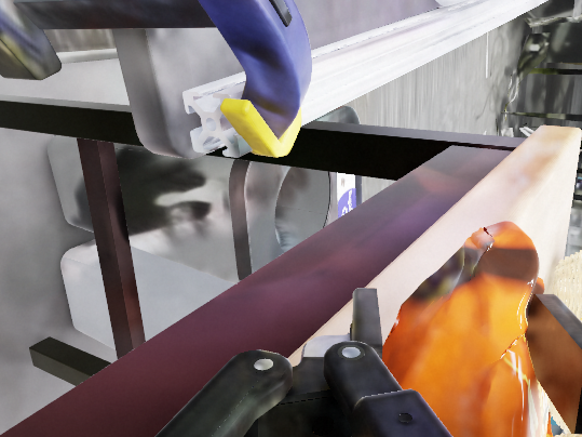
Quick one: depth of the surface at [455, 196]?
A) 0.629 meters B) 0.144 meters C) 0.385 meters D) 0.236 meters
C) 0.385 meters
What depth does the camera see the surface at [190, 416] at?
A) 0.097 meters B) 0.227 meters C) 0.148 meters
A) 0.097 meters
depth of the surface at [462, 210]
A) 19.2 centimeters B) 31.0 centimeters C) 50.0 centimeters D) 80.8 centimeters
B) 31.0 centimeters
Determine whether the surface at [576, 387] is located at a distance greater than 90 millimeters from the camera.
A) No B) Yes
B) Yes
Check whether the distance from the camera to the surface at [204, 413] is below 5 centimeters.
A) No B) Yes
A) No
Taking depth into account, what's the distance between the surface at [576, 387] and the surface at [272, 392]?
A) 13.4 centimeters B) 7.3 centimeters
B) 7.3 centimeters
